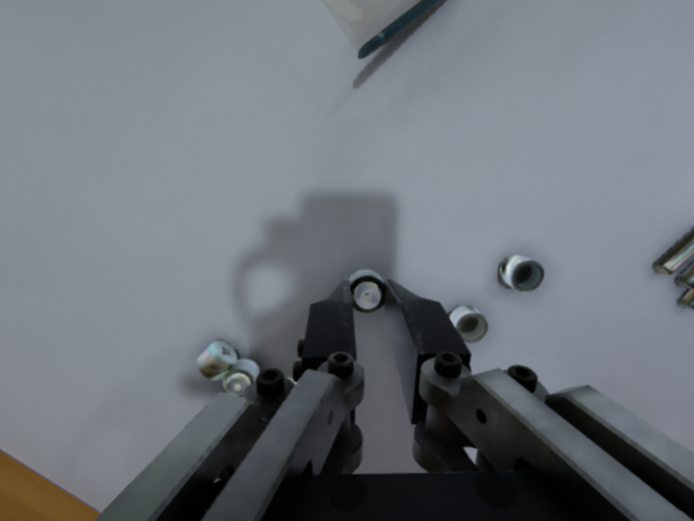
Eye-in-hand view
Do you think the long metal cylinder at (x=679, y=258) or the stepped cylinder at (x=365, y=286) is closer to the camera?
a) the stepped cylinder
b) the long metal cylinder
a) the stepped cylinder
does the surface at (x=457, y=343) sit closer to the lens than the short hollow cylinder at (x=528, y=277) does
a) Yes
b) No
a) Yes
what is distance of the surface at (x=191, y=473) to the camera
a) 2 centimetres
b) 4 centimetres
b) 4 centimetres
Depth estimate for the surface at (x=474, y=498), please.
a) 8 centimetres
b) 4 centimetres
b) 4 centimetres
